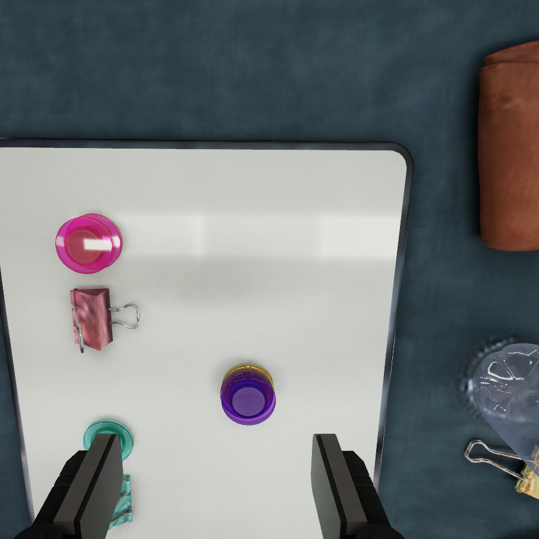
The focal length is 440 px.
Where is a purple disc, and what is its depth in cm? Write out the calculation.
Pixel: (252, 398)
Edges: (221, 399), (275, 399)
Size in pixels = 275 - 221 = 54 px
Physical size ≈ 3.0 cm
Depth = focal length × physical size / size in pixels = 440 × 3.0 / 54 = 24.4 cm
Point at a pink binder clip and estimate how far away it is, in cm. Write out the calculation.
Pixel: (87, 316)
Edges: (73, 321), (139, 314)
Size in pixels = √((139 - 73)² + (321 - 314)²) = 66 px
Physical size ≈ 3.7 cm
Depth = focal length × physical size / size in pixels = 440 × 3.7 / 66 = 24.7 cm
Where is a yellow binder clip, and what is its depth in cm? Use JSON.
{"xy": [523, 484], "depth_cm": 27.2}
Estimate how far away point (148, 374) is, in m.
0.26
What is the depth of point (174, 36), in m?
0.22
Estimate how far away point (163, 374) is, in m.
0.26
